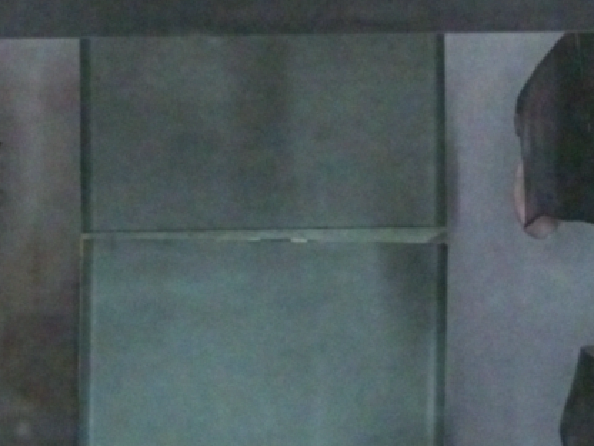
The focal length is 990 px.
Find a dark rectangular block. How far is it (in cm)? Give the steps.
Pixel: (279, 378)
Edge pixels: (80, 343), (446, 349)
Apparent span = √((446 − 80)² + (349 − 343)²) = 366 px
Actual span ≈ 3.6 cm
Depth = focal length × actual span / apparent span = 990 × 3.6 / 366 = 9.7 cm
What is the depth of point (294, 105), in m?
0.10
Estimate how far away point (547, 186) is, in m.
0.11
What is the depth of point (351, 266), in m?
0.10
